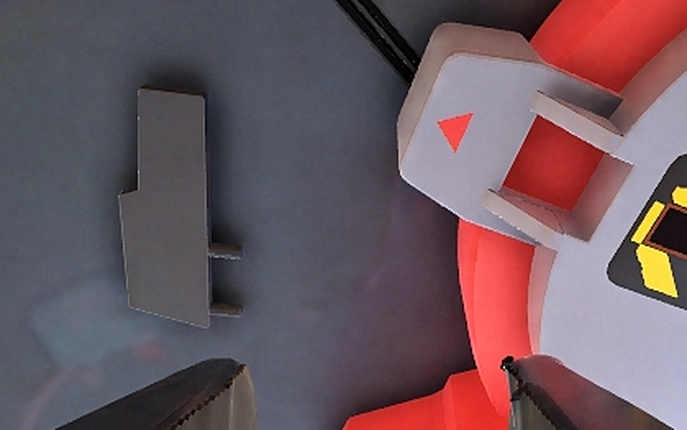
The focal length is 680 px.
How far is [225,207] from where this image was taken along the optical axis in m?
0.180

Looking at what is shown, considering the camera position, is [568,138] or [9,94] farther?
[9,94]

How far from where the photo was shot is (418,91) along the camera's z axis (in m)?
0.143

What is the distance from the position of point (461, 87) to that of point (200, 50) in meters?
0.066

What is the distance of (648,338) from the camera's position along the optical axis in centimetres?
13.8

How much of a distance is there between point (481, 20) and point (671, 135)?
0.054 m

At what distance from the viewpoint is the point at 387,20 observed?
0.513 feet

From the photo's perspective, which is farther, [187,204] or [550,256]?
[187,204]

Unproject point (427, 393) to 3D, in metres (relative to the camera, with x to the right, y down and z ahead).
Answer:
(0.026, 0.055, 0.203)

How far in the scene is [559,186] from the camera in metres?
0.141

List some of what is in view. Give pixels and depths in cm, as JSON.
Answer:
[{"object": "dark grey stepped plate", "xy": [154, 220], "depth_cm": 17.7}]

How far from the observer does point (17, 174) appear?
0.589 ft

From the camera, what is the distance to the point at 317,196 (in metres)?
0.176

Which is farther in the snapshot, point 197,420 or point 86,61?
point 86,61

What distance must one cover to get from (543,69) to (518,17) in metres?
0.034

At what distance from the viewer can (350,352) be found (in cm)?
19.8

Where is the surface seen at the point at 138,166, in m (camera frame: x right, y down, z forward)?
(-0.049, -0.011, 0.171)

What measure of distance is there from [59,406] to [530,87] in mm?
170
